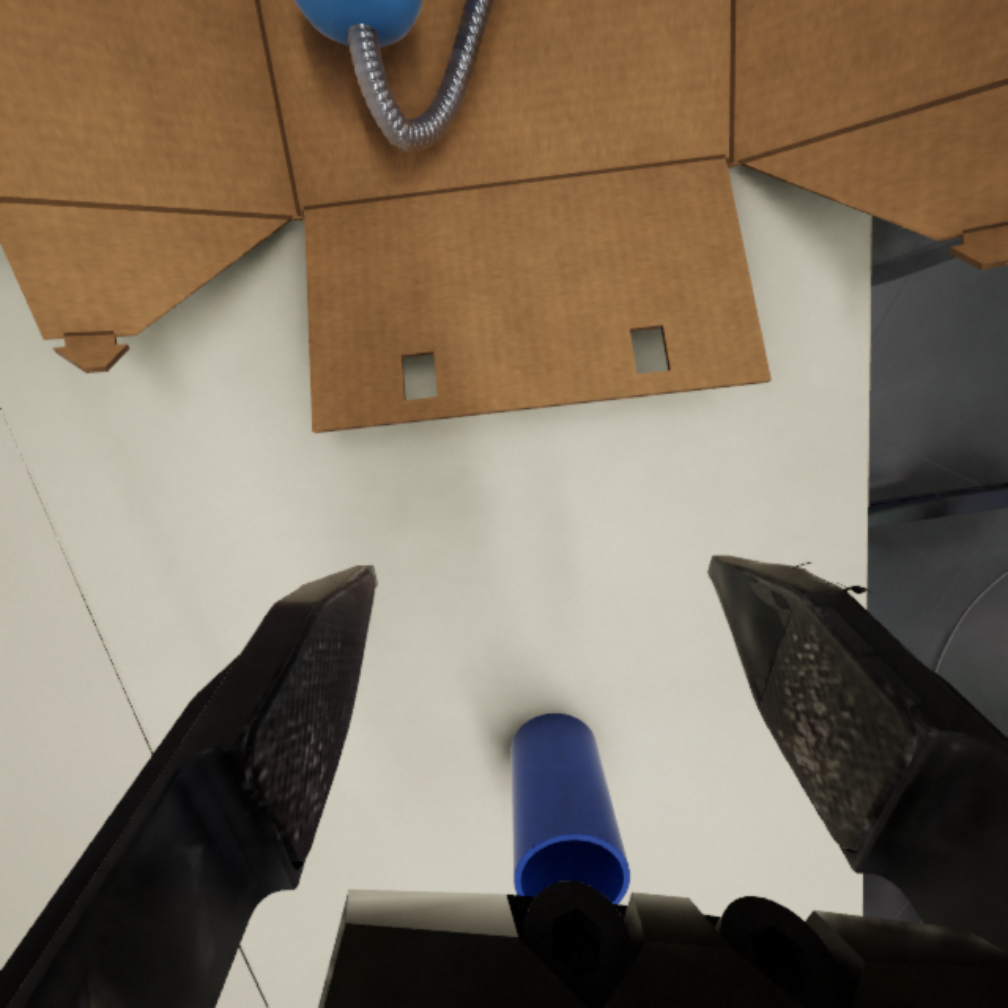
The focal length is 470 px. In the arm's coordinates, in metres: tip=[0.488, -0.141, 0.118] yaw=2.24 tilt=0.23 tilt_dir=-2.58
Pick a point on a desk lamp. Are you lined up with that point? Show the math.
Desk lamp: pixel (386, 22)
Spot straight below the gripper: (521, 466)
Error right in the picture ≈ -0.043 m
Error up in the picture ≈ 0.153 m
Picture right, in the arm's axes = (cos(yaw), sin(yaw)) = (cos(2.24), sin(2.24)) = (-0.620, 0.784)
Picture up, in the arm's axes = (-sin(yaw), cos(yaw)) = (-0.784, -0.620)
Move = error right · picture right + error up · picture up = -0.043 · (-0.620, 0.784) + 0.153 · (-0.784, -0.620) = (-0.093, -0.129) m
New position = tip + move = (0.488, -0.141) + (-0.093, -0.129) = (0.395, -0.270) m
Distance to move = √((-0.093)² + (-0.129)²) = 0.159 m
Lined up (within 0.02 m)? 0.159 ≥ 0.02, so no
